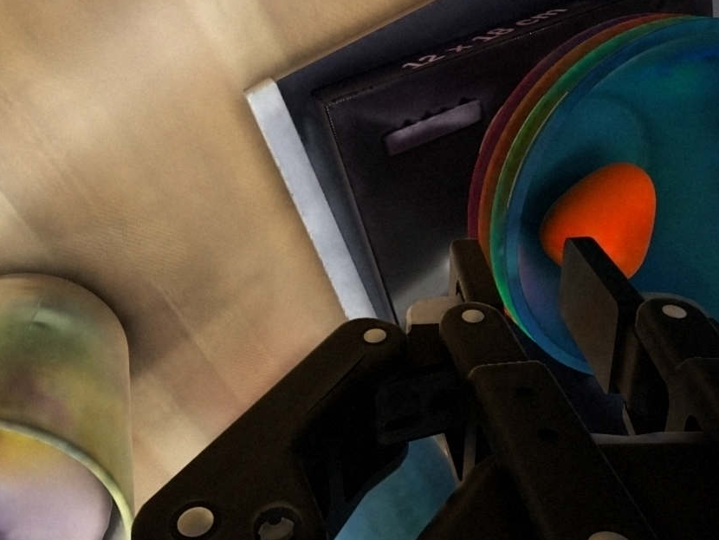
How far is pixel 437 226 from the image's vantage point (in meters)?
0.279

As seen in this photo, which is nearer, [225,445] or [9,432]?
[225,445]

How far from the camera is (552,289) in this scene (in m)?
0.243

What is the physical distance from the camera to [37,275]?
0.922 feet

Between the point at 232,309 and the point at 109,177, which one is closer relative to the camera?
the point at 109,177

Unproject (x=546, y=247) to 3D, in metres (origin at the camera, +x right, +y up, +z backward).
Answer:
(0.069, 0.008, -0.242)

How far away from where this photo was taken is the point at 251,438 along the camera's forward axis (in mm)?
92

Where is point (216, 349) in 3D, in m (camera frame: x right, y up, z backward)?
(-0.071, -0.040, -0.328)

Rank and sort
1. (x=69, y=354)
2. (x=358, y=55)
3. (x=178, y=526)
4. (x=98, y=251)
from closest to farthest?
1. (x=178, y=526)
2. (x=69, y=354)
3. (x=358, y=55)
4. (x=98, y=251)

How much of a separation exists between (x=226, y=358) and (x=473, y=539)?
0.267m

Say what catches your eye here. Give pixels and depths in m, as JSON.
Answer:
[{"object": "book", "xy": [300, 150], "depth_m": 0.280}]

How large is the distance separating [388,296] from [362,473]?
0.568 ft

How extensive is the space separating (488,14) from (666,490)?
0.782ft

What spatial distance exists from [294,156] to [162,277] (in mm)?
87

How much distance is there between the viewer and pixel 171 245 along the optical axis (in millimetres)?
300

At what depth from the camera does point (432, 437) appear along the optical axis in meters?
0.342

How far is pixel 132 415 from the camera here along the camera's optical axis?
33.0 centimetres

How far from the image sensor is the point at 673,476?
0.086 meters
